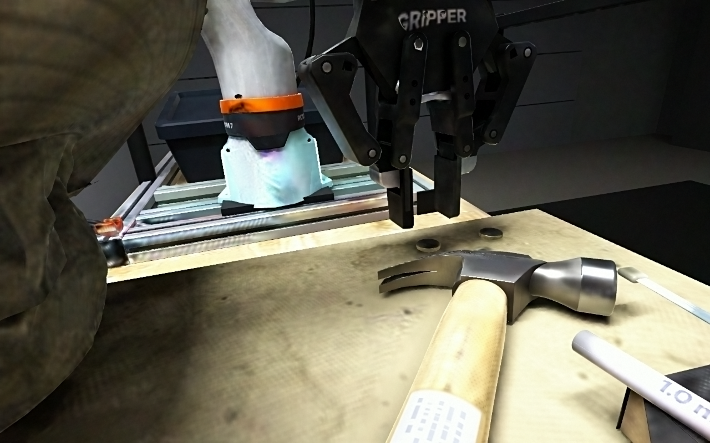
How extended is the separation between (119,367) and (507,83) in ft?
0.79

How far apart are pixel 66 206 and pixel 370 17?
0.504ft

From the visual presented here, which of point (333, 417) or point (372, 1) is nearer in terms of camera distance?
point (333, 417)

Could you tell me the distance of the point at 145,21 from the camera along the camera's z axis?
125 millimetres

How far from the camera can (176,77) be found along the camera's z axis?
22.9 centimetres

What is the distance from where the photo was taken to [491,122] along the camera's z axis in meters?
0.22

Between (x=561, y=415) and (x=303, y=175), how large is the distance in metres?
0.49

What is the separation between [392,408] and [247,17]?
488 mm

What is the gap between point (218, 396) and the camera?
142 mm

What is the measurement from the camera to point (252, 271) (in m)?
0.23

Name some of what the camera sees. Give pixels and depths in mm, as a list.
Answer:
- white zip tie (630, 276): 161 mm
- hammer (457, 367): 120 mm
- white ballpoint pen (627, 372): 107 mm

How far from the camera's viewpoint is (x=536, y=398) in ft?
0.43

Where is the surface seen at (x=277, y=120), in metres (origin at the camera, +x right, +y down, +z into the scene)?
(-0.109, -0.143, 0.526)

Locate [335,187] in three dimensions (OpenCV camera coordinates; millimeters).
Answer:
(-34, -59, 644)

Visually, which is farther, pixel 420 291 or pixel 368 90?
pixel 368 90

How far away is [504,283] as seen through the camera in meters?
0.16

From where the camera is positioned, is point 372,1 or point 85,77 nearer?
point 85,77

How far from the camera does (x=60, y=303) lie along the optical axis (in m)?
0.12
